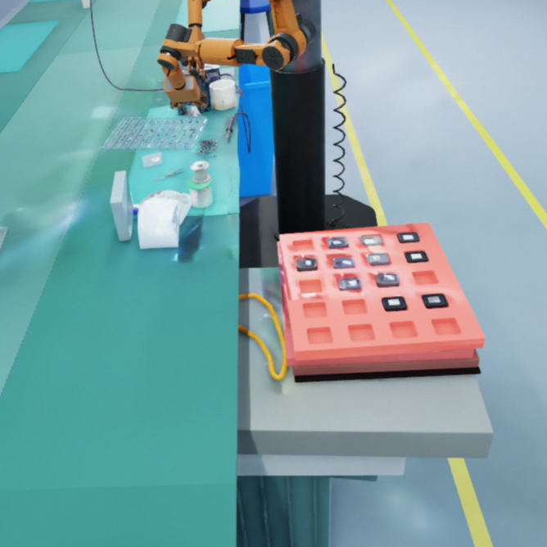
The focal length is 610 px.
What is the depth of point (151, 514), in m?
0.931
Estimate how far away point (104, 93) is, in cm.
235.9
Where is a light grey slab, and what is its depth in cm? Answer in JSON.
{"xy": [336, 431], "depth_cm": 115.2}
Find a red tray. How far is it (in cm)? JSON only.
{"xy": [347, 367], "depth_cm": 124.1}
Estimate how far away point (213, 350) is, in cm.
119.6
